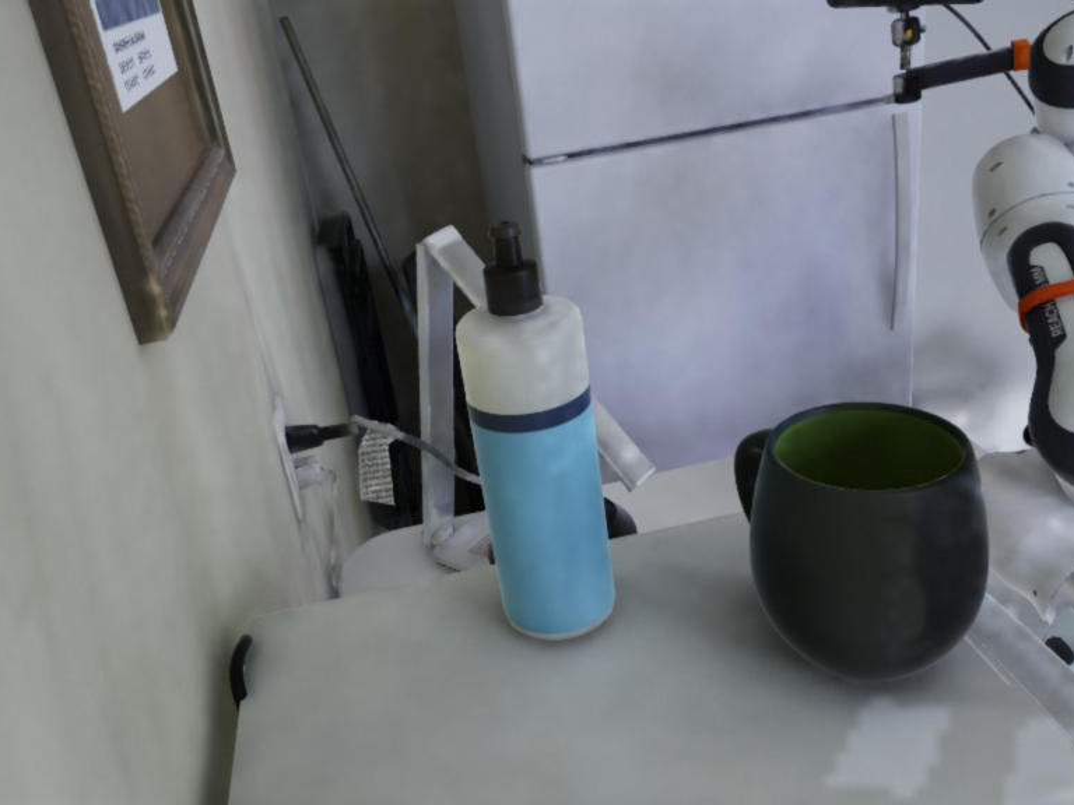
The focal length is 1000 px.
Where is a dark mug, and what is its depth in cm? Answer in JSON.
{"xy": [898, 549], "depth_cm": 40.8}
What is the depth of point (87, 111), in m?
0.465
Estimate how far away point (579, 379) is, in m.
0.468
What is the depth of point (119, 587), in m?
0.403
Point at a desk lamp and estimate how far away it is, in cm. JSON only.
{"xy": [435, 291], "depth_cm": 102.7}
